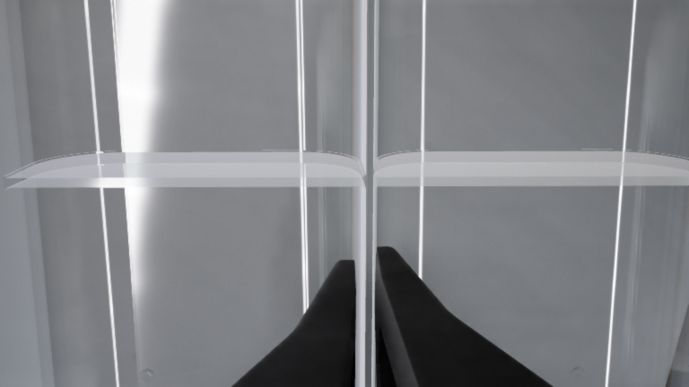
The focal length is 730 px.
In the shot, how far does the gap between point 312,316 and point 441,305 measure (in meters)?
0.02

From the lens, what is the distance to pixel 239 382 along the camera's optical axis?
0.08m

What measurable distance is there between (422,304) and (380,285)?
0.01m

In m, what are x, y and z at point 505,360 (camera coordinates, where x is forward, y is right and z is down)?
(0.081, 0.018, 0.018)

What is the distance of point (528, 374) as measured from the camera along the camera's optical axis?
0.254ft

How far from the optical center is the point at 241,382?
8.2 centimetres

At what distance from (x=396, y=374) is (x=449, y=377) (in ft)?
0.07

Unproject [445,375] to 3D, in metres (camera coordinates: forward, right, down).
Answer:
(0.077, 0.011, 0.019)

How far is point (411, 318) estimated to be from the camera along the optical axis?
0.307 ft

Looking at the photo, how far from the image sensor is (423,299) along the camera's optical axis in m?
0.10

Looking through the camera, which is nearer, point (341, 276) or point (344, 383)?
point (344, 383)

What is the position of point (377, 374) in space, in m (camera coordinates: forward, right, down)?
(0.124, 0.006, 0.031)

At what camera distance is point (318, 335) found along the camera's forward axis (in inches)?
3.75

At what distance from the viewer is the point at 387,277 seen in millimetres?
110

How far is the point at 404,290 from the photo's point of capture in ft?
0.34

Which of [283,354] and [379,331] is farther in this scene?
[379,331]

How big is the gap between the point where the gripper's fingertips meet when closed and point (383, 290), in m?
0.03

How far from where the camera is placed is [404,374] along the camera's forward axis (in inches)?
3.43

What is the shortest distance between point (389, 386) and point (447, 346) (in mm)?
35

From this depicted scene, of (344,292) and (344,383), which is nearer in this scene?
(344,383)

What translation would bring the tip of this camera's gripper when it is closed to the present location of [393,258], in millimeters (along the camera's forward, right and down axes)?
(-14, 4, -5)
